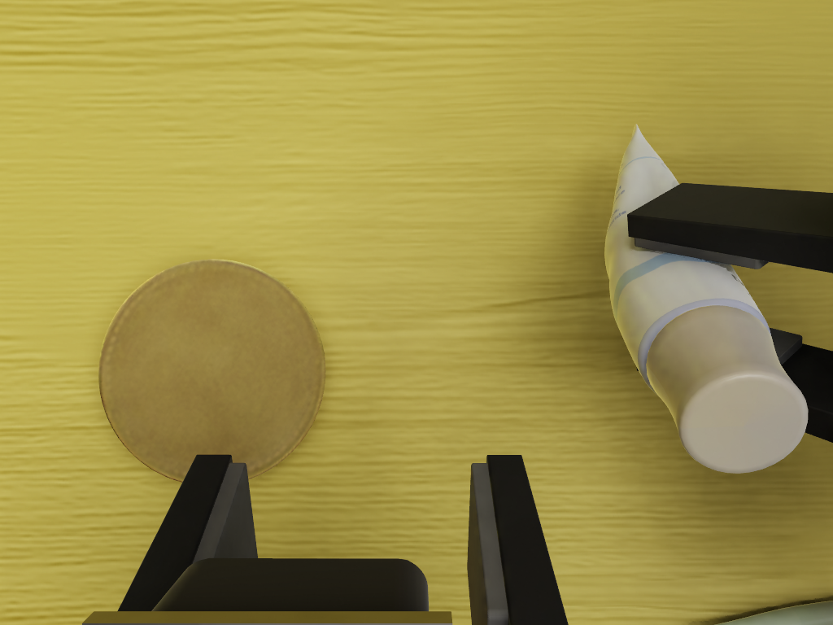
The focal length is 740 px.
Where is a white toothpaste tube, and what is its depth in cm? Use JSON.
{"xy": [645, 287], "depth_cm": 19.0}
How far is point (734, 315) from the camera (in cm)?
16.7
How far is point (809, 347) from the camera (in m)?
0.210
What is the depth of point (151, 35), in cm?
33.6
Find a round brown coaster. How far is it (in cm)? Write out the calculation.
Position in the image: (210, 348)
Edges: (98, 375), (325, 364)
Apparent span = sqrt((325 - 98)**2 + (375 - 364)**2) = 227 px
Real span ~ 10.0 cm
Depth = focal length * real span / apparent span = 740 * 10.0 / 227 = 32.6 cm
